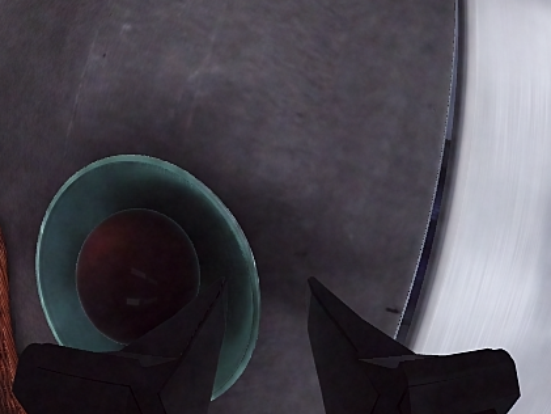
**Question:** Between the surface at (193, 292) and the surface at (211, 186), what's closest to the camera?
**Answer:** surface at (193, 292)

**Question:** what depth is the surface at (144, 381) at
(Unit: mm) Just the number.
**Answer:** 51

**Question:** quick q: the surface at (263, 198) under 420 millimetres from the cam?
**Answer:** yes

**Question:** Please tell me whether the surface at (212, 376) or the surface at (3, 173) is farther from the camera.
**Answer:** surface at (3, 173)

